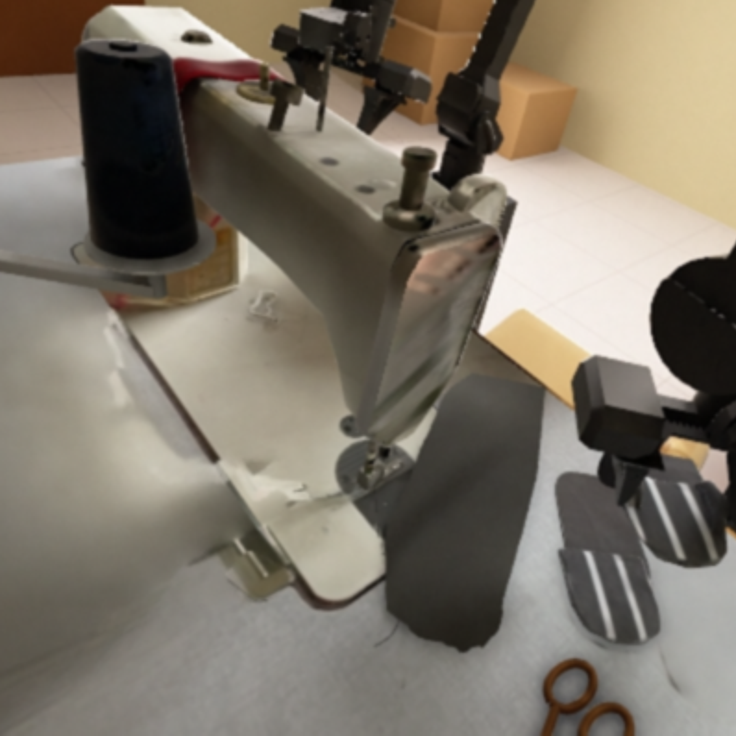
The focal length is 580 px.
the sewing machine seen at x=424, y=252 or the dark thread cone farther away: the dark thread cone
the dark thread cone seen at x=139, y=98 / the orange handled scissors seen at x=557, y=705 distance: 43.4 cm
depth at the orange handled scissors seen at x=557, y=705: 34.5 cm
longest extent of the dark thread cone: 13.2 cm
